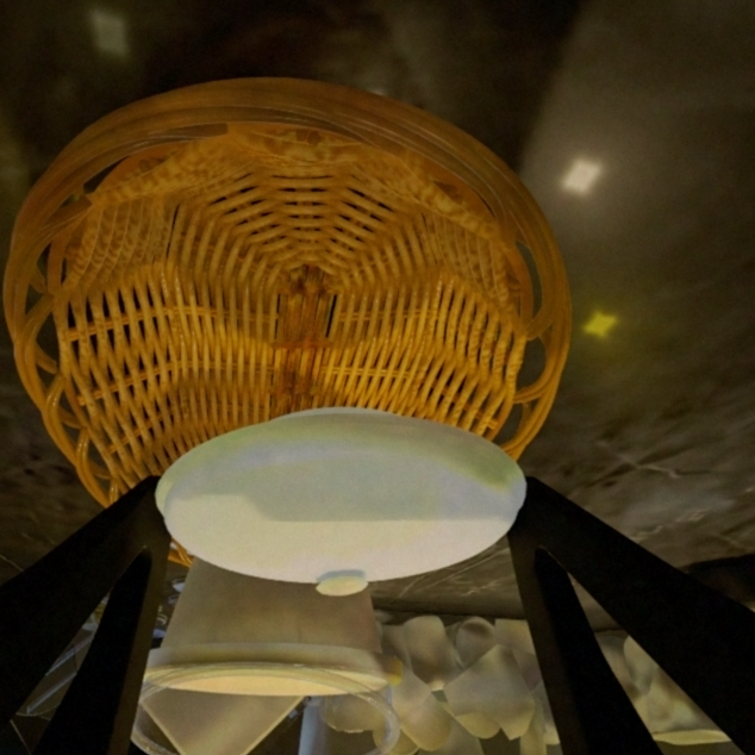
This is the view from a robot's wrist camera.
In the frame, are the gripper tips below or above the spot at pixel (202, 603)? Above
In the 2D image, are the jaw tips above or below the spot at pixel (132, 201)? Below
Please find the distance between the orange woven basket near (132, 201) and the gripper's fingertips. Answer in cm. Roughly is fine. About 8 cm
